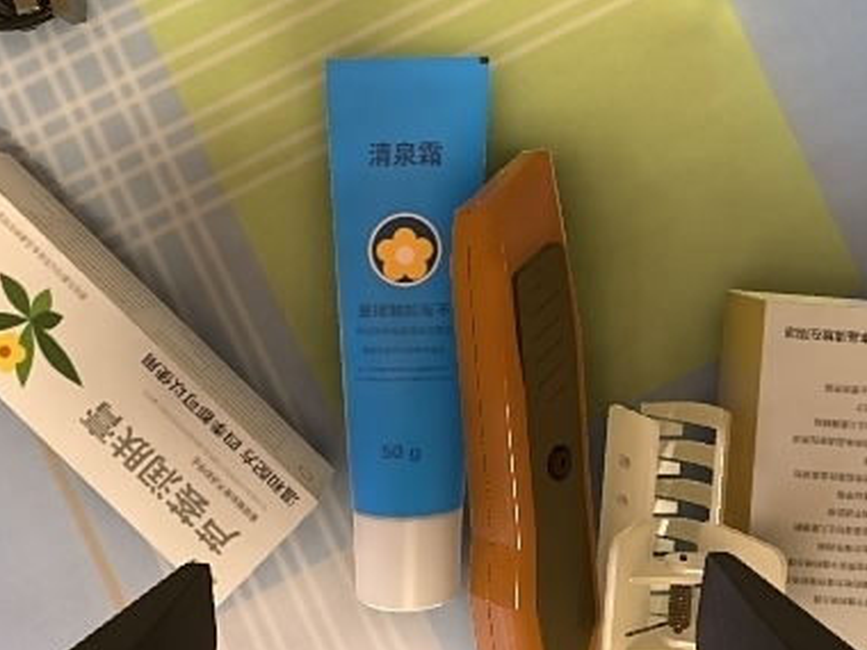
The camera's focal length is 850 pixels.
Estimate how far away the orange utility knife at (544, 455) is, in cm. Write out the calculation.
Physical span ≈ 3.2 cm
Edge pixels: (465, 461), (588, 452)
Span in the image = √((588 − 465)² + (461 − 452)²) = 123 px
Depth = focal length × physical span ÷ span in the image = 850 × 3.2 ÷ 123 = 22.1 cm
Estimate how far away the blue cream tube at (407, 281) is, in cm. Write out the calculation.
Physical span ≈ 14.2 cm
Edge pixels: (407, 57), (407, 611)
Span in the image = 611 − 57 = 554 px
Depth = focal length × physical span ÷ span in the image = 850 × 14.2 ÷ 554 = 21.8 cm
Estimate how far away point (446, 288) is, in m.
0.221
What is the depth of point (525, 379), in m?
0.208
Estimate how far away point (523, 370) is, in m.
0.208
